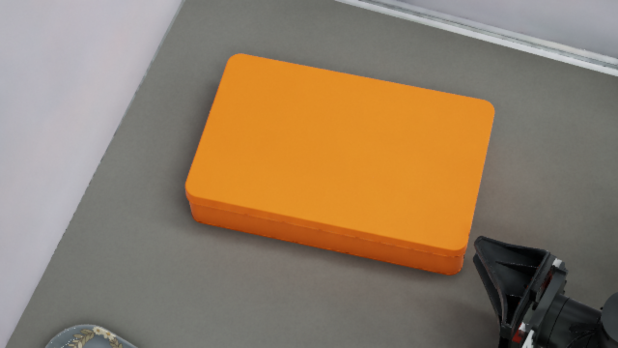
Q: The orange box lid at x=294, y=142 is how far from the camera? A rough figure will do.
A: 1.4 metres
Q: I'd like the distance from the camera to point x=48, y=72. A rough figure will do.
A: 1.3 metres
Q: If I'm looking through this camera, how far away is point x=382, y=331? A rough figure will do.
A: 1.4 metres
